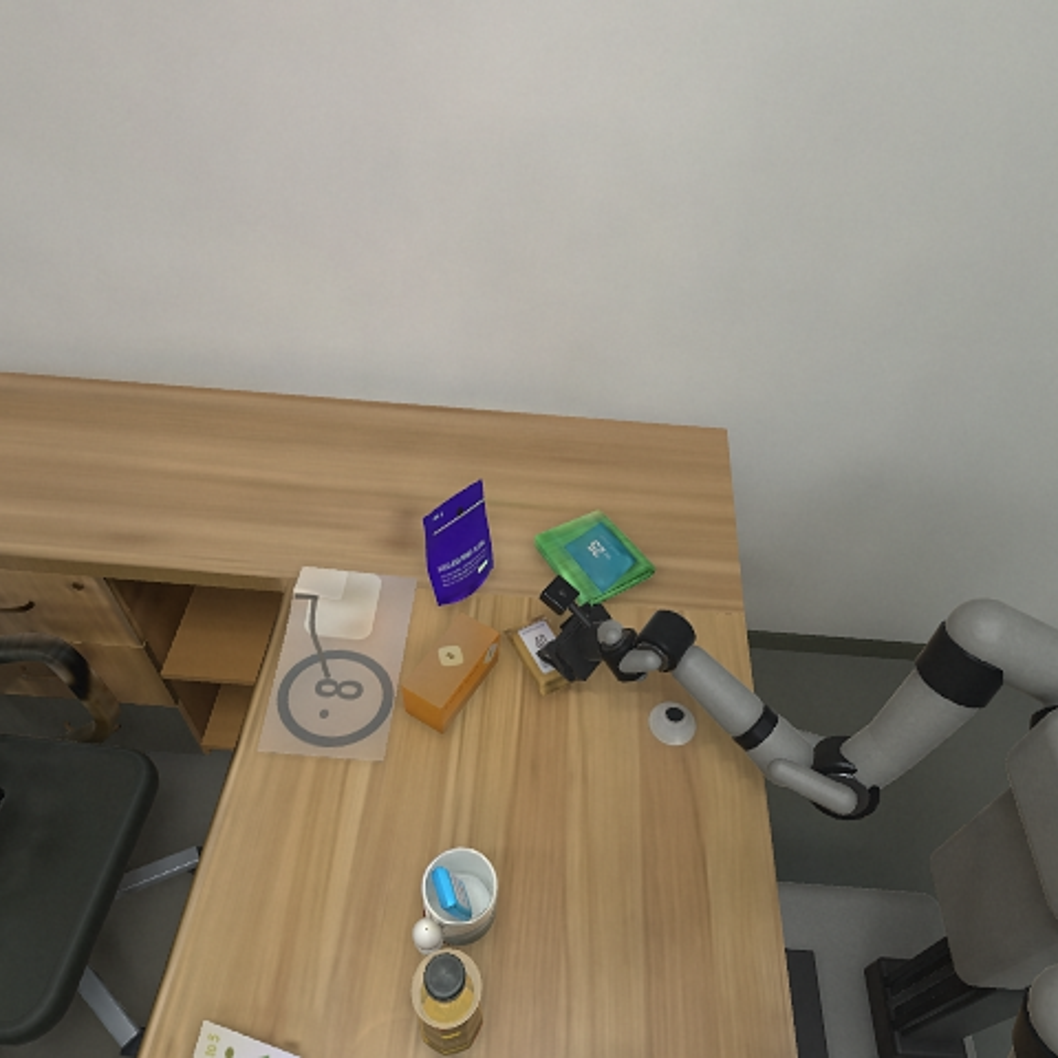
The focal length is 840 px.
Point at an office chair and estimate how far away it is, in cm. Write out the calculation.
Location: (45, 922)
Endpoints: (20, 633), (20, 1046)
Size in pixels = 1046 − 633 = 413 px
Physical size ≈ 63.1 cm
Distance from the camera = focal length × physical size ÷ size in pixels = 840 × 63.1 ÷ 413 = 128.3 cm
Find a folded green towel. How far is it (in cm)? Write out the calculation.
Location: (552, 549)
Endpoints: (568, 522), (622, 592)
Size in pixels = √((622 − 568)² + (592 − 522)²) = 88 px
Physical size ≈ 15.9 cm
Distance from the camera = focal length × physical size ÷ size in pixels = 840 × 15.9 ÷ 88 = 151.8 cm
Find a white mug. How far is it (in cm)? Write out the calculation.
Location: (474, 882)
Endpoints: (449, 945), (468, 848)
Size in pixels = √((468 − 449)² + (945 − 848)²) = 99 px
Physical size ≈ 11.7 cm
Distance from the camera = focal length × physical size ÷ size in pixels = 840 × 11.7 ÷ 99 = 99.3 cm
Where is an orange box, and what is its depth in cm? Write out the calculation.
Location: (459, 677)
Endpoints: (416, 718), (485, 626)
Size in pixels = √((485 − 416)² + (718 − 626)²) = 115 px
Physical size ≈ 16.7 cm
Distance from the camera = focal length × physical size ÷ size in pixels = 840 × 16.7 ÷ 115 = 122.0 cm
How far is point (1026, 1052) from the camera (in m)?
0.749
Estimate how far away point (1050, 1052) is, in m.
0.718
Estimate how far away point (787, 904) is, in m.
1.675
